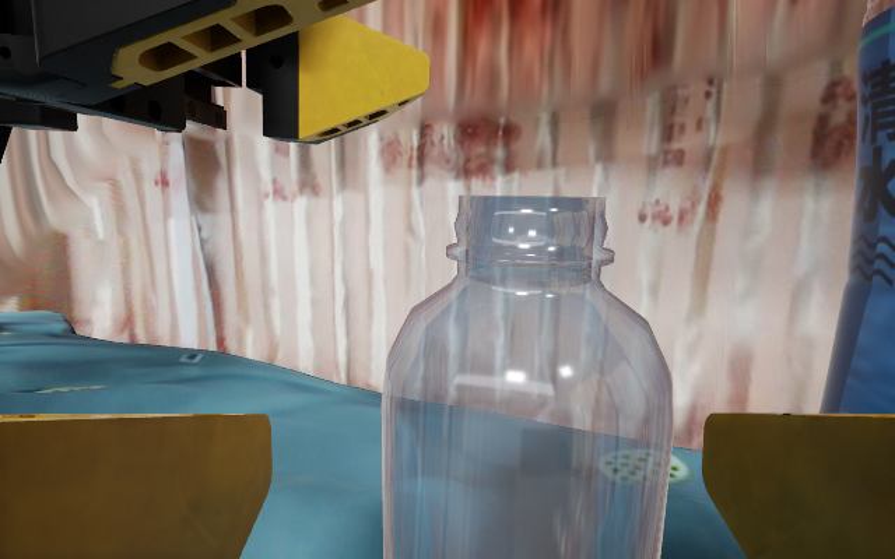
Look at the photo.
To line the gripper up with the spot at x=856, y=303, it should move 11.4 cm to the right and 1.8 cm up.
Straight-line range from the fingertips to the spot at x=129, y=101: 13.5 cm.
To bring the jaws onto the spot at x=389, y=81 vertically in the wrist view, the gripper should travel 10.1 cm up.
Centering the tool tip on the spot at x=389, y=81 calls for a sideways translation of 3.2 cm to the left.
